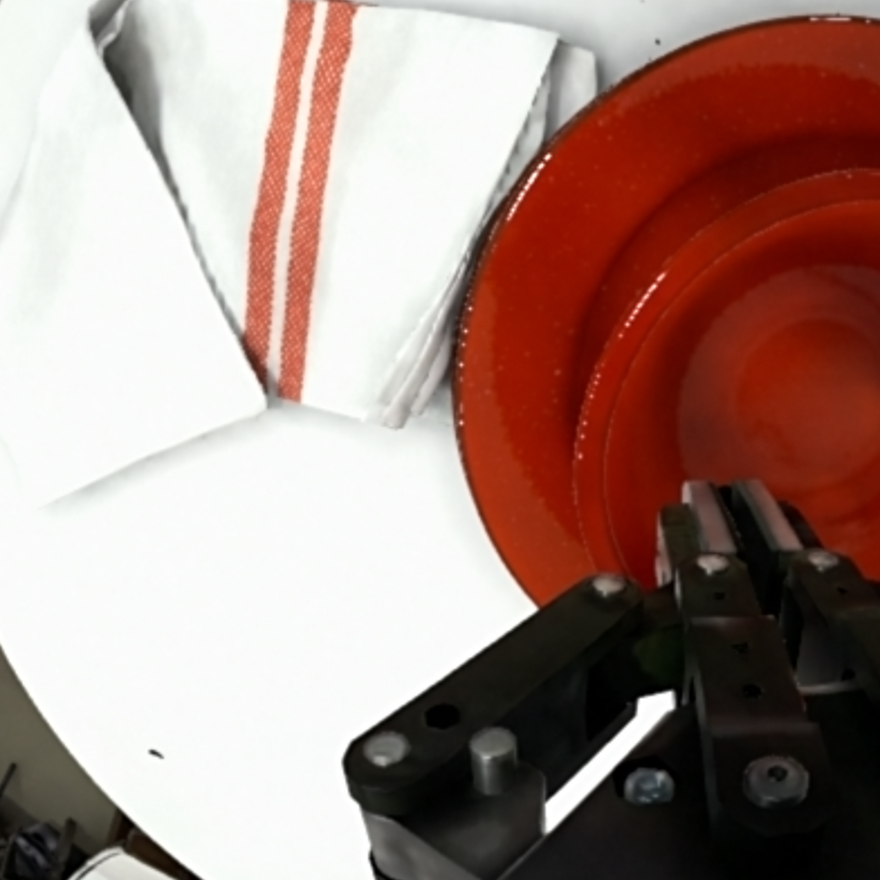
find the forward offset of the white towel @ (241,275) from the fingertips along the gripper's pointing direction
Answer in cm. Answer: Around 8.5cm
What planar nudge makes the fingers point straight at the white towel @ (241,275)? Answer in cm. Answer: 14.4cm left, 4.7cm up
